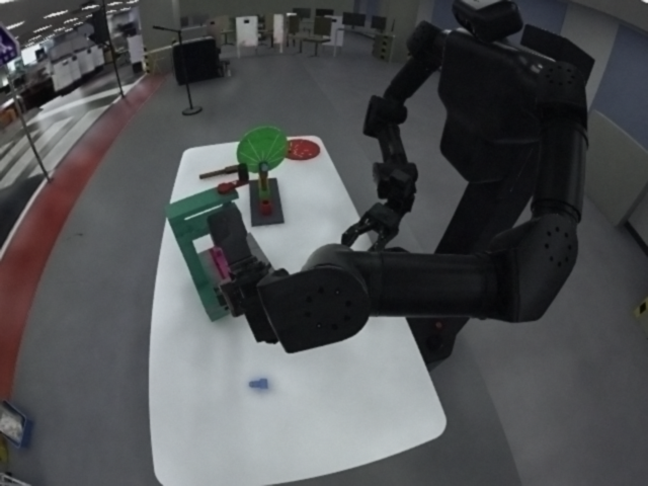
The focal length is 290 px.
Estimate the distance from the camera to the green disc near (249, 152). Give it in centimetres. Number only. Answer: 73.1
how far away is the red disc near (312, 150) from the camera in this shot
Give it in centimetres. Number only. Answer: 111.3
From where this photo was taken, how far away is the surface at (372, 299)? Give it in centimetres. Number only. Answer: 28.7
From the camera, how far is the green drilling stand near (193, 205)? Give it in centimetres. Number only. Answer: 45.4
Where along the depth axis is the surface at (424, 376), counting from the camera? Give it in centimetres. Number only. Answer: 54.8
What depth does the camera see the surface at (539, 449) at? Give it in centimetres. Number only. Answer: 94.2
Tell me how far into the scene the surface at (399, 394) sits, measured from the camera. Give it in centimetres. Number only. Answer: 52.0
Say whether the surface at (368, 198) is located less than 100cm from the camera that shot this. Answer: No.
